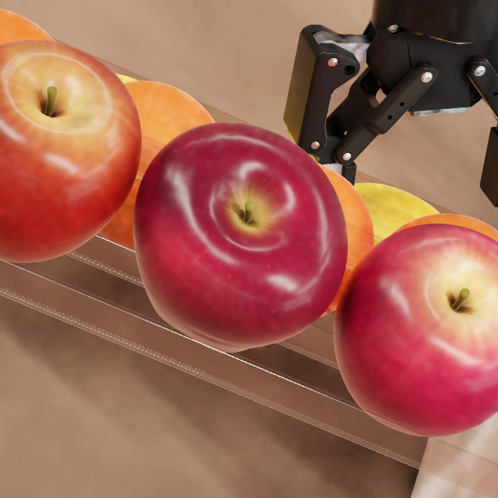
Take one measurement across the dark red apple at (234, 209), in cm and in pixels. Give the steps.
True size ≈ 8.4 cm
Endpoints: (214, 122), (265, 345)
Size in the image = √((265 − 214)² + (345 − 122)²) = 229 px
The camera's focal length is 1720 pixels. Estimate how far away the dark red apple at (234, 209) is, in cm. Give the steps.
Distance from the camera = focal length × true size / size in the image = 1720 × 8.4 / 229 = 63.1 cm
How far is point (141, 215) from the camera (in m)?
0.63
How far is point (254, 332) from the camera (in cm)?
62.3
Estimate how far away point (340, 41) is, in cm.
81.8
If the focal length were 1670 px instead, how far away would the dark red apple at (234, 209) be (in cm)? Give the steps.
Distance from the camera = focal length × true size / size in the image = 1670 × 8.4 / 229 = 61.3 cm
